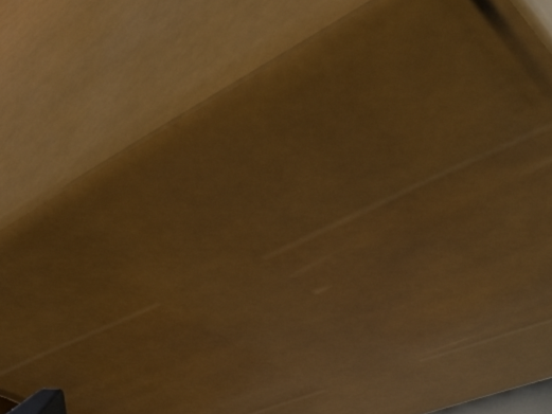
Which is the more faraway one, the surface at (54, 194) or the surface at (416, 333)?
the surface at (416, 333)

How far back from the lens is the surface at (461, 299)?
12.5 centimeters

Is the surface at (38, 54) nearer than 20 centimeters to the camera or not? Reply YES or NO.
YES

Can you tell if the surface at (408, 277) is more than 6.2 centimeters away from the camera? Reply YES or NO.
YES

Which of the surface at (215, 19) and the surface at (455, 334) is at the greater distance from the camera?
the surface at (455, 334)

From the surface at (215, 19), how far is the surface at (38, 54)?
5.6 centimeters

